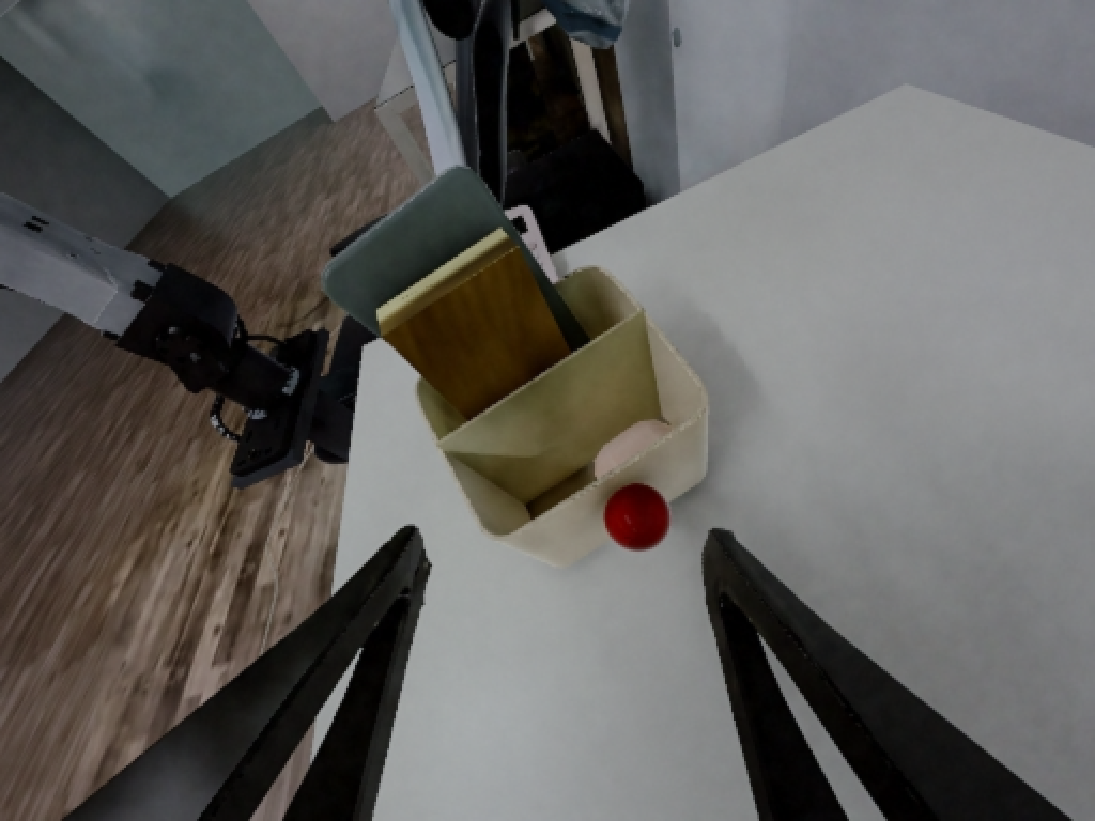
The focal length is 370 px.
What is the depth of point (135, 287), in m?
0.306
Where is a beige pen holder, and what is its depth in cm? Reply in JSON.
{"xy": [512, 492], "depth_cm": 23.9}
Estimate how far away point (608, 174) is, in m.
0.943
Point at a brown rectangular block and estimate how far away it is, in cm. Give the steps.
Position in the image: (501, 347)
Edges: (417, 369), (538, 288)
Size in pixels = √((538 - 417)² + (369 - 288)²) = 146 px
True size ≈ 6.2 cm
Distance = focal length × true size / size in pixels = 370 × 6.2 / 146 = 15.7 cm
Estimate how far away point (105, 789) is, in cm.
4.2
